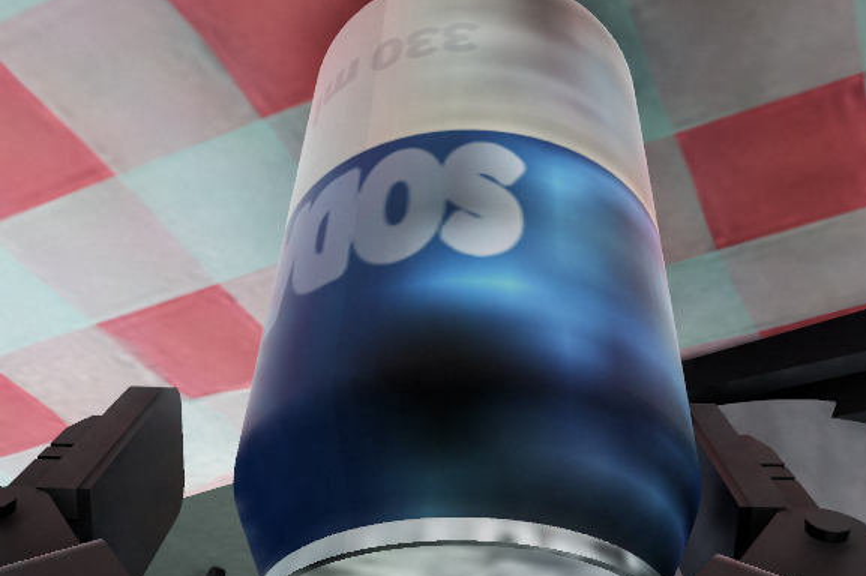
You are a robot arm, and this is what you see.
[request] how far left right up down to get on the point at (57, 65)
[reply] 0.077 m to the left, 0.060 m up
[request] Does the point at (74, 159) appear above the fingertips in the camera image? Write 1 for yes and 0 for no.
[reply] 1
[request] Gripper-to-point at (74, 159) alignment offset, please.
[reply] 0.081 m to the left, 0.038 m up
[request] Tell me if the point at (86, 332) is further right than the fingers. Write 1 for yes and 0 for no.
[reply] 0
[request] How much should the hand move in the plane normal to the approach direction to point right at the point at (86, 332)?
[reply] 0.098 m to the left, 0.014 m down
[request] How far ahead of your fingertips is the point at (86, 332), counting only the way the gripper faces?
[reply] Approximately 0.105 m
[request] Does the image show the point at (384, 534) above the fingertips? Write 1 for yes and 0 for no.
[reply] 0
